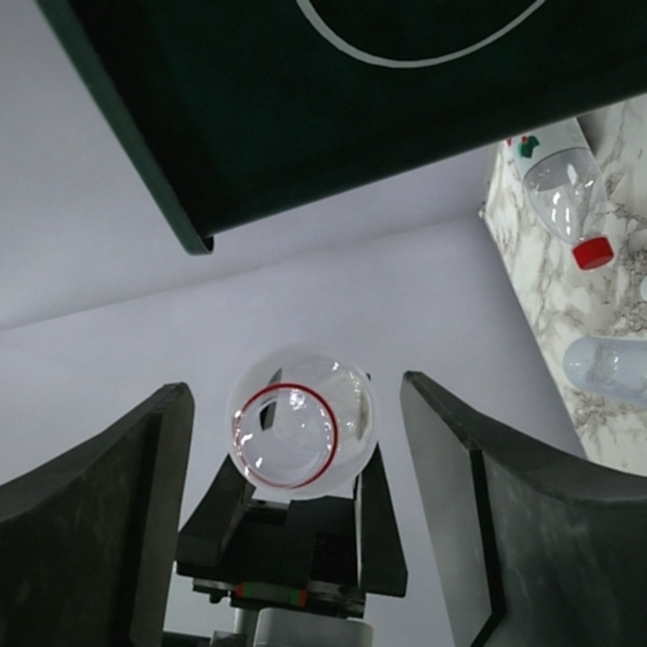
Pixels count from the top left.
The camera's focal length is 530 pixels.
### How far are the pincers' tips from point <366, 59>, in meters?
I estimate 0.162 meters.

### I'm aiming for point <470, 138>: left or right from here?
Easy: right.

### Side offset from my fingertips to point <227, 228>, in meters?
Looks like 0.040 meters to the left.

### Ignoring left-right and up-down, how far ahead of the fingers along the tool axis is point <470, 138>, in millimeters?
Point <470, 138> is 184 millimeters ahead.

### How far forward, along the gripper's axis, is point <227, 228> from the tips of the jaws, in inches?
Estimated 6.5 inches.

